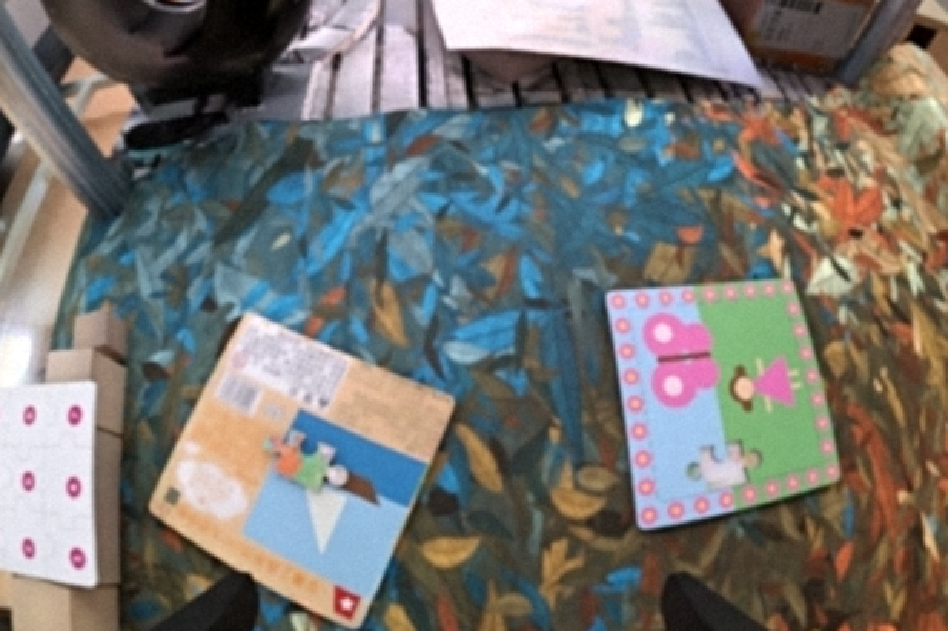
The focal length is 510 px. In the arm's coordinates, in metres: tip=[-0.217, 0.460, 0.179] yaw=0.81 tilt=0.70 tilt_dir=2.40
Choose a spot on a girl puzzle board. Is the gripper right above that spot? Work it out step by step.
Girl puzzle board: at (744, 369)
Going straight down, the gripper lands at: (464, 551)
Offset right in the image ≈ 0.177 m
Offset up in the image ≈ 0.097 m
Image right, in the arm's axes = (cos(yaw), sin(yaw)) = (cos(0.81), sin(0.81)) = (0.689, 0.724)
Image up, in the arm's axes = (-sin(yaw), cos(yaw)) = (-0.724, 0.689)
Move = offset right × image right + offset up × image up = 0.177 × (0.689, 0.724) + 0.097 × (-0.724, 0.689) = (0.052, 0.195) m
Target = tip + move = (-0.217, 0.460) + (0.052, 0.195) = (-0.165, 0.655) m
Length of the move = √(0.052² + 0.195²) = 0.202 m
Lined up (within 0.02 m)? 0.202 ≥ 0.02, so no
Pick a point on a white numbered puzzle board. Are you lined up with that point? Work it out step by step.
White numbered puzzle board: at (20, 482)
Going straight down, the gripper lands at: (464, 551)
Offset right in the image ≈ -0.262 m
Offset up in the image ≈ -0.001 m
Image right, in the arm's axes = (cos(yaw), sin(yaw)) = (cos(0.81), sin(0.81)) = (0.689, 0.724)
Image up, in the arm's axes = (-sin(yaw), cos(yaw)) = (-0.724, 0.689)
Move = offset right × image right + offset up × image up = -0.262 × (0.689, 0.724) + (-0.001) × (-0.724, 0.689) = (-0.180, -0.190) m
Target = tip + move = (-0.217, 0.460) + (-0.180, -0.190) = (-0.397, 0.270) m
Length of the move = √((-0.180)² + (-0.190)²) = 0.262 m
Lined up (within 0.02 m)? 0.262 ≥ 0.02, so no
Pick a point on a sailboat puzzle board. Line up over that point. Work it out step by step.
Sailboat puzzle board: at (367, 413)
Going straight down, the gripper lands at: (464, 551)
Offset right in the image ≈ -0.055 m
Offset up in the image ≈ 0.077 m
Image right, in the arm's axes = (cos(yaw), sin(yaw)) = (cos(0.81), sin(0.81)) = (0.689, 0.724)
Image up, in the arm's axes = (-sin(yaw), cos(yaw)) = (-0.724, 0.689)
Move = offset right × image right + offset up × image up = -0.055 × (0.689, 0.724) + 0.077 × (-0.724, 0.689) = (-0.094, 0.013) m
Target = tip + move = (-0.217, 0.460) + (-0.094, 0.013) = (-0.311, 0.473) m
Length of the move = √((-0.094)² + 0.013²) = 0.095 m
Lined up before the move (within 0.02 m)? 0.095 ≥ 0.02, so no
